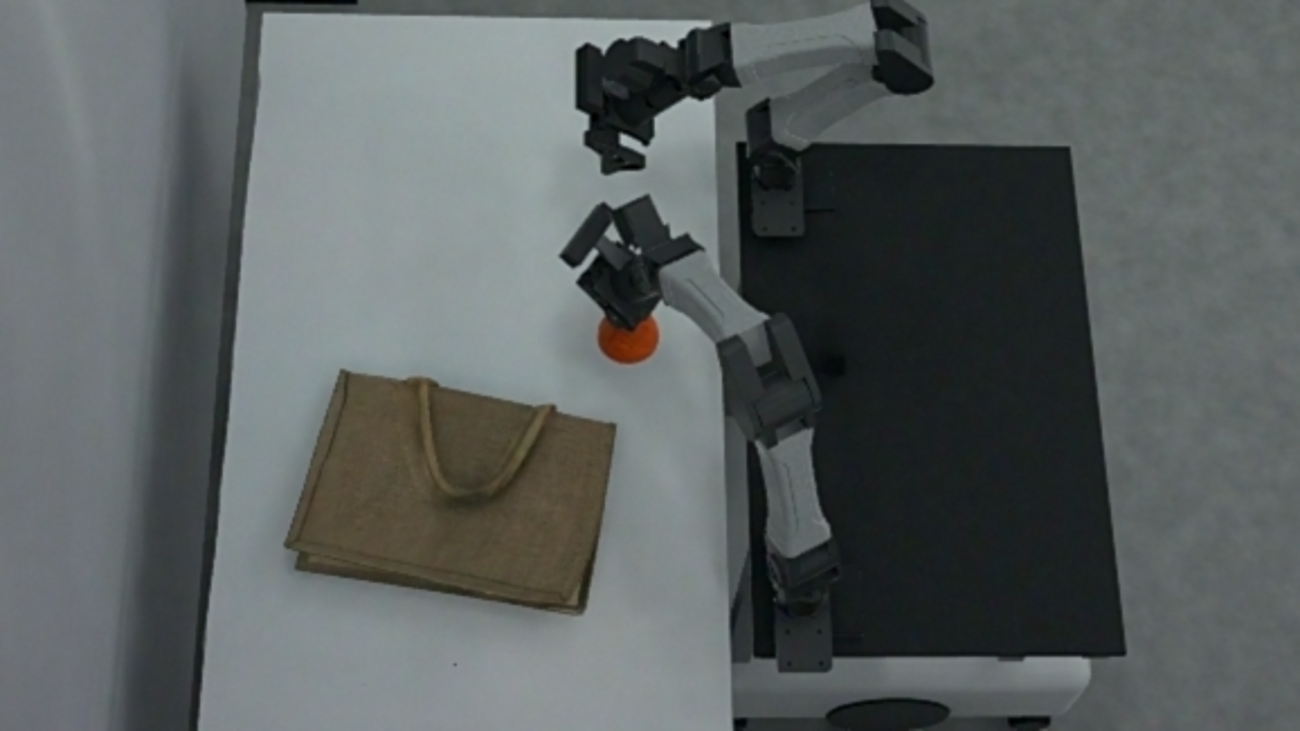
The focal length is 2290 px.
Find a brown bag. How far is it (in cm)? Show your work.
Location: (459, 525)
Edge pixels: (310, 465), (602, 513)
Size in pixels = √((602 − 310)² + (513 − 465)²) = 296 px
True size ≈ 38.5 cm
Depth = focal length × true size / size in pixels = 2290 × 38.5 / 296 = 297.9 cm
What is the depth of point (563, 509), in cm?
299.8
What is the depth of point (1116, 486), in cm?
392.3
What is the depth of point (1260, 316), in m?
4.097
